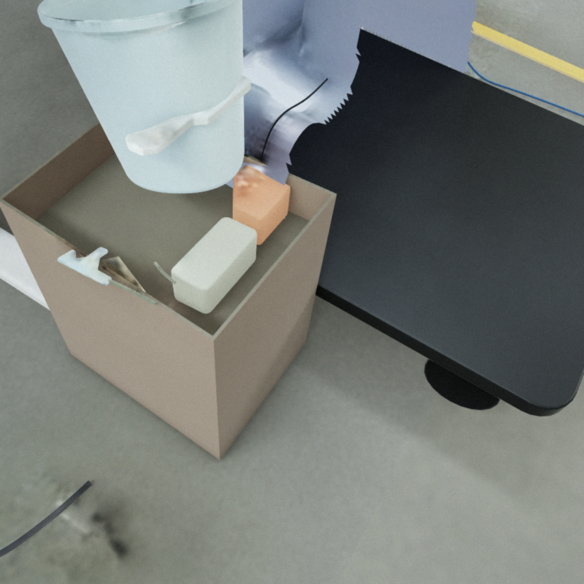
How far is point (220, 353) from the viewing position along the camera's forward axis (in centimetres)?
61.4

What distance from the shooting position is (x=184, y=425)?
851 mm

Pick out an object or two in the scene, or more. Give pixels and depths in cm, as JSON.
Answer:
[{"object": "small white box", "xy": [193, 281], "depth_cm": 62.0}]

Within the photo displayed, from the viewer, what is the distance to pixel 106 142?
2.467 ft

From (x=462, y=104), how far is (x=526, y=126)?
118 millimetres

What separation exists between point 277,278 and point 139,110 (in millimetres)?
220

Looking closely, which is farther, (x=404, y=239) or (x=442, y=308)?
(x=404, y=239)

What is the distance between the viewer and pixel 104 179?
2.469ft

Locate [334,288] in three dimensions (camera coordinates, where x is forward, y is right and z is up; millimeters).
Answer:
(843, 60, 5)

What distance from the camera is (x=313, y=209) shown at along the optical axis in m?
0.723

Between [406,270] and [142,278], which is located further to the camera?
[406,270]

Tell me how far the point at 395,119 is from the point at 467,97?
15.9cm

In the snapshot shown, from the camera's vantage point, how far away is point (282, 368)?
3.059 ft

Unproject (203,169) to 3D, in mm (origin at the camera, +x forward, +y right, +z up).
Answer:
(613, -90, 125)

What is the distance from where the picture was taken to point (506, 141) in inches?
41.05

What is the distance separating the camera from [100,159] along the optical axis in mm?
759

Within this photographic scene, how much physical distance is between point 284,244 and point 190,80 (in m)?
0.235

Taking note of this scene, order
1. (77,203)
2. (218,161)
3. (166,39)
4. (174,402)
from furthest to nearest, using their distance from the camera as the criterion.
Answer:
(174,402) → (77,203) → (218,161) → (166,39)
